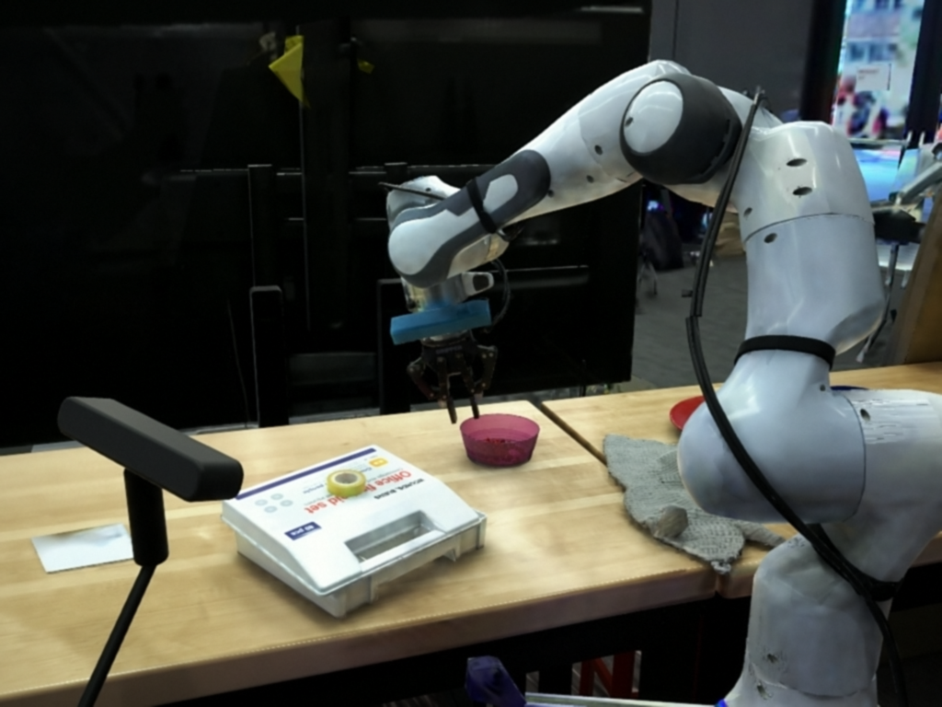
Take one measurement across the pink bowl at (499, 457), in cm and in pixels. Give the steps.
True span ≈ 10.7 cm
Edge pixels: (462, 440), (536, 440)
Apparent span = 536 - 462 = 74 px
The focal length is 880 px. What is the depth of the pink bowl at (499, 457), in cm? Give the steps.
Distance from the camera = focal length · true span / apparent span = 880 · 10.7 / 74 = 127.2 cm
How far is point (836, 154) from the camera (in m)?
0.750
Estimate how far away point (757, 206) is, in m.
0.765
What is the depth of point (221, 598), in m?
0.942
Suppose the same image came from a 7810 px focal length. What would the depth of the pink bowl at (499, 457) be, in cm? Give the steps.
Distance from the camera = focal length · true span / apparent span = 7810 · 10.7 / 74 = 1129.3 cm
